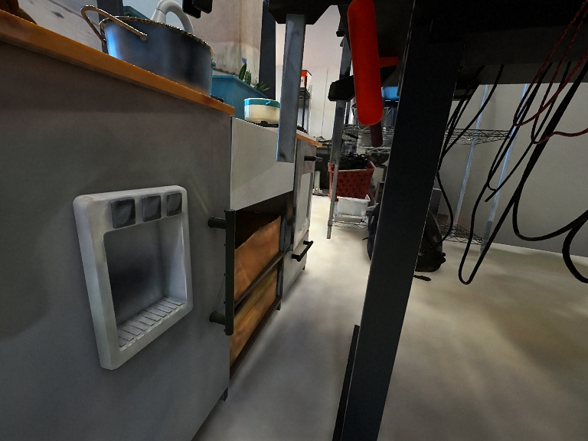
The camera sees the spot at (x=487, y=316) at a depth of 87.0 centimetres.
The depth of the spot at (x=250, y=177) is 45.3 centimetres.
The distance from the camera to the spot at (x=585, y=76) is 43.0 centimetres.
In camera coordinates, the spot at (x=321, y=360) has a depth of 62.6 centimetres.
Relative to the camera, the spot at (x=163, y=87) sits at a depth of 24.0 centimetres.
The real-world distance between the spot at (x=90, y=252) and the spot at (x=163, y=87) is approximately 16.7 centimetres.
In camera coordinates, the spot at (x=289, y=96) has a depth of 22.6 centimetres.
